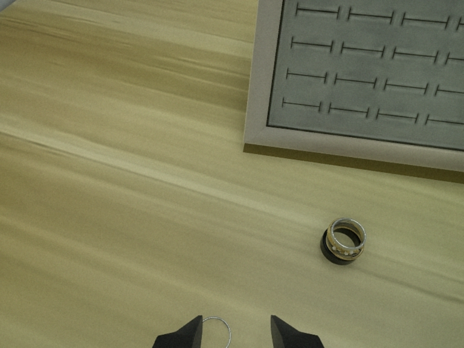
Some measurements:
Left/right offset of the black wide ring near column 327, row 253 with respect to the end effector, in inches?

2.1in right to line up with the black wide ring near column 327, row 253.

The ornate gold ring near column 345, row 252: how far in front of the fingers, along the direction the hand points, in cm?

The ornate gold ring near column 345, row 252 is 4.2cm ahead.

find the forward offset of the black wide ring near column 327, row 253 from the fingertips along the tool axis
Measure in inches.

Approximately 2.0in.

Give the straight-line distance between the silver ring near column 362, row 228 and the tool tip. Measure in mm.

Looks like 91mm.

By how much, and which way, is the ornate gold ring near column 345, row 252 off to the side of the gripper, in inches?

My estimate is 2.4in right.

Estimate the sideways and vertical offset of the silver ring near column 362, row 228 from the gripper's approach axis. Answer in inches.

To line the gripper up with the silver ring near column 362, row 228 in its own frame, it should move 2.8in right and 1.2in up.

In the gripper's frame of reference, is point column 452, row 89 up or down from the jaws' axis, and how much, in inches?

The up/down offset of point column 452, row 89 from the tool axis, in the gripper's frame, is 4.5in up.

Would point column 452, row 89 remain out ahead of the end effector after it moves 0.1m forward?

no

